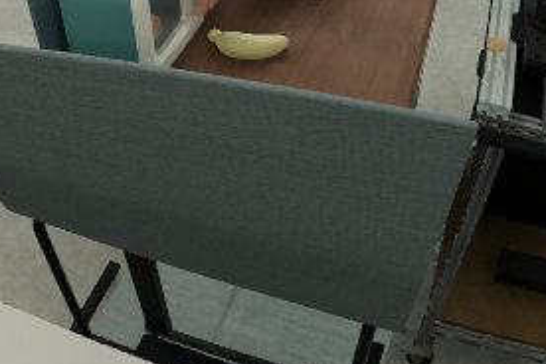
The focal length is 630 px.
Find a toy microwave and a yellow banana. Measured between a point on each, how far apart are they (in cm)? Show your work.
Toy microwave: pixel (121, 12), depth ≈ 62.7 cm
Yellow banana: pixel (256, 44), depth ≈ 72.6 cm
Difference across the image ≈ 14.1 cm
Depth difference = 72.6 - 62.7 = 9.9 cm
Distance = √(difference across the image² + depth difference²) = √(14.1² + 9.9²) = 17.2 cm
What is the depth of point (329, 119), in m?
0.500
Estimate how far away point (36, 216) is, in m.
0.888
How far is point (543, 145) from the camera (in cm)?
68.7
